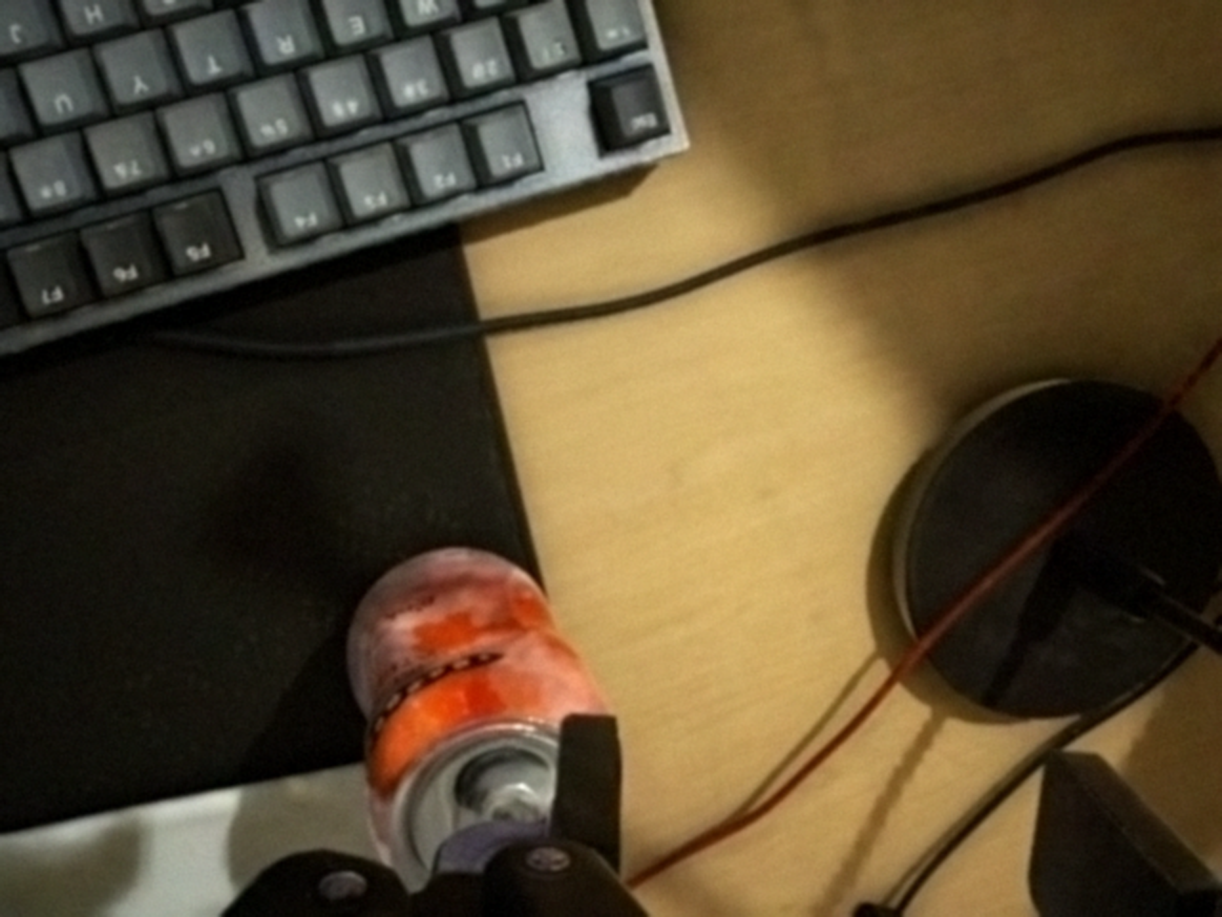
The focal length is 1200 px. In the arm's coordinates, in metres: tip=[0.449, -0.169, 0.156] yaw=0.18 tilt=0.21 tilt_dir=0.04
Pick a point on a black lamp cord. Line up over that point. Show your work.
Black lamp cord: at (986, 810)
Going straight down, the gripper lands at: (545, 433)
Offset right in the image ≈ 0.173 m
Offset up in the image ≈ -0.134 m
Image right, in the arm's axes = (cos(yaw), sin(yaw)) = (cos(0.18), sin(0.18)) = (0.984, 0.179)
Image up, in the arm's axes = (-sin(yaw), cos(yaw)) = (-0.179, 0.984)
Move = offset right × image right + offset up × image up = 0.173 × (0.984, 0.179) + (-0.134) × (-0.179, 0.984) = (0.194, -0.101) m
Target = tip + move = (0.449, -0.169) + (0.194, -0.101) = (0.643, -0.270) m
Distance to move = √(0.194² + (-0.101)²) = 0.219 m
Lined up already (within 0.02 m)? 0.219 ≥ 0.02, so no
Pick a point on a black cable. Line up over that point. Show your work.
Black cable: at (753, 258)
Going straight down, the gripper lands at: (545, 433)
Offset right in the image ≈ 0.062 m
Offset up in the image ≈ 0.060 m
Image right, in the arm's axes = (cos(yaw), sin(yaw)) = (cos(0.18), sin(0.18)) = (0.984, 0.179)
Image up, in the arm's axes = (-sin(yaw), cos(yaw)) = (-0.179, 0.984)
Move = offset right × image right + offset up × image up = 0.062 × (0.984, 0.179) + 0.060 × (-0.179, 0.984) = (0.050, 0.070) m
Target = tip + move = (0.449, -0.169) + (0.050, 0.070) = (0.499, -0.099) m
Distance to move = √(0.050² + 0.070²) = 0.086 m
Lined up already (within 0.02 m)? 0.086 ≥ 0.02, so no
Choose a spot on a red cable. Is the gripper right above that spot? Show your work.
Red cable: at (1009, 562)
Going straight down, the gripper lands at: (545, 433)
Offset right in the image ≈ 0.157 m
Offset up in the image ≈ -0.034 m
Image right, in the arm's axes = (cos(yaw), sin(yaw)) = (cos(0.18), sin(0.18)) = (0.984, 0.179)
Image up, in the arm's axes = (-sin(yaw), cos(yaw)) = (-0.179, 0.984)
Move = offset right × image right + offset up × image up = 0.157 × (0.984, 0.179) + (-0.034) × (-0.179, 0.984) = (0.161, -0.005) m
Target = tip + move = (0.449, -0.169) + (0.161, -0.005) = (0.610, -0.174) m
Distance to move = √(0.161² + (-0.005)²) = 0.161 m
Lined up (within 0.02 m)? 0.161 ≥ 0.02, so no
